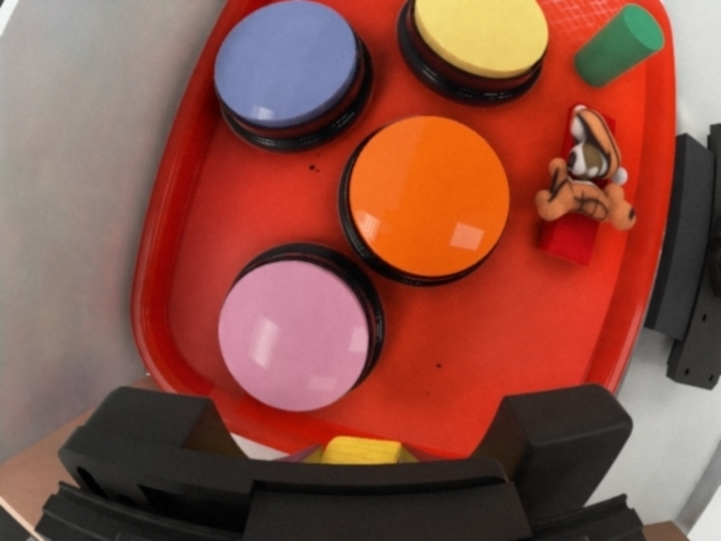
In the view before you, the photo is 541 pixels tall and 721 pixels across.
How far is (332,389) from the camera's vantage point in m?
0.151

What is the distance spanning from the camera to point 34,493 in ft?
0.263

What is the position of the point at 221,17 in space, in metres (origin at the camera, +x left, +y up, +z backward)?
(0.084, 0.152, -0.161)

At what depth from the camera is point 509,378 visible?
0.599 ft

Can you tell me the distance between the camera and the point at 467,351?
183 mm

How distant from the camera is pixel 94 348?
154mm

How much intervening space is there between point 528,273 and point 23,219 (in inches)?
9.50

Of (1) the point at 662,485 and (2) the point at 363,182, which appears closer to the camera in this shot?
(2) the point at 363,182

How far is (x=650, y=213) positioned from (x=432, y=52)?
159mm

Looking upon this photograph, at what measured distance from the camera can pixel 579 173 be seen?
146 mm

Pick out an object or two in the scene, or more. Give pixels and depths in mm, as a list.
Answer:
- green cylinder block (605,51): 131 mm
- orange tiger plush toy (600,163): 140 mm
- orange button (401,205): 140 mm
- blue button (298,72): 138 mm
- pink button (300,308): 147 mm

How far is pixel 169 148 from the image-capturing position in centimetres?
16.9

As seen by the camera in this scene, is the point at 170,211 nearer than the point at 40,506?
No

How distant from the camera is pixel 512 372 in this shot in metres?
0.182

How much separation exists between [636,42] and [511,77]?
0.074 meters

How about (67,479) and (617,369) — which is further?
(617,369)

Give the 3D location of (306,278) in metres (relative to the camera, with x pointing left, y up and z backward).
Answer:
(0.023, -0.003, -0.148)

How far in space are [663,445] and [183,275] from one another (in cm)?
41.2
